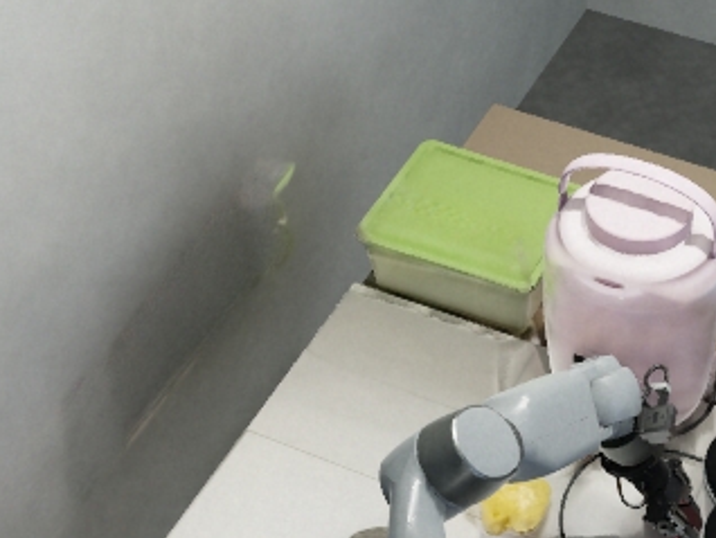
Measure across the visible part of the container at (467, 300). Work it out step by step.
Physical size ≈ 24.9 cm
Edge pixels: (376, 276), (537, 307)
Apparent size = sqrt((537 - 376)^2 + (307 - 276)^2) = 164 px
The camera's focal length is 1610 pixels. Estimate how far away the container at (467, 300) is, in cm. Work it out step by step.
Depth = focal length * physical size / apparent size = 1610 * 24.9 / 164 = 244.4 cm
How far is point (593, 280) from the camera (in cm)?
200.6
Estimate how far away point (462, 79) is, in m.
3.580
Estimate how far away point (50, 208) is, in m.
2.268
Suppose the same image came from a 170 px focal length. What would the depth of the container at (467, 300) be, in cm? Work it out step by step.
Depth = focal length * physical size / apparent size = 170 * 24.9 / 164 = 25.8 cm
